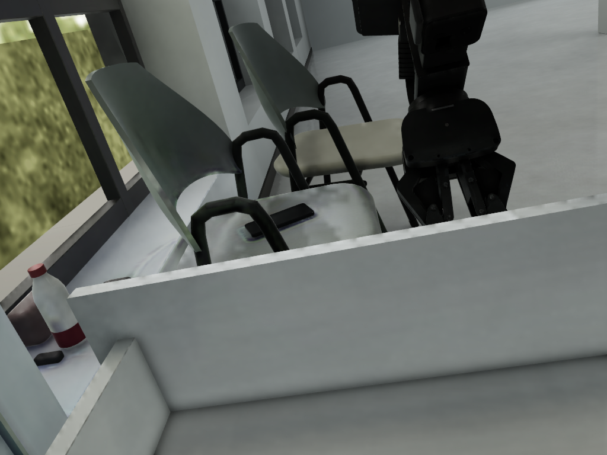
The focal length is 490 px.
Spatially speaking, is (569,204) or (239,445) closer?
(569,204)

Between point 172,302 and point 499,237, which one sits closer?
point 499,237

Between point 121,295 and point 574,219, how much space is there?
317 millimetres

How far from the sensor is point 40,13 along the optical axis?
53.73 inches

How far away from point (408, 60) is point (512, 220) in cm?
21.9

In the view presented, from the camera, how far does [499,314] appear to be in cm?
34.8

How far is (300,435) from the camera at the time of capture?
35.7 centimetres

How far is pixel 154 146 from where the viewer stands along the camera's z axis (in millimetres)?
1077

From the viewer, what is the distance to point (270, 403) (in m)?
0.39

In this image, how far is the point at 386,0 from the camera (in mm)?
460

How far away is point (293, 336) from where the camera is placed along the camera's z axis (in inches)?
14.50

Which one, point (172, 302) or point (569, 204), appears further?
point (172, 302)

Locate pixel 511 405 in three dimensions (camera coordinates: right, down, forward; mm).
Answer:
(143, 123, 337)

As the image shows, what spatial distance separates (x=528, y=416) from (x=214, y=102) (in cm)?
192.1

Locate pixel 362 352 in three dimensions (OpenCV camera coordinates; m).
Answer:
(0.045, 0.095, 0.371)

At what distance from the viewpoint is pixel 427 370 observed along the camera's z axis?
37.4cm

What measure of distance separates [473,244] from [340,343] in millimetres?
122
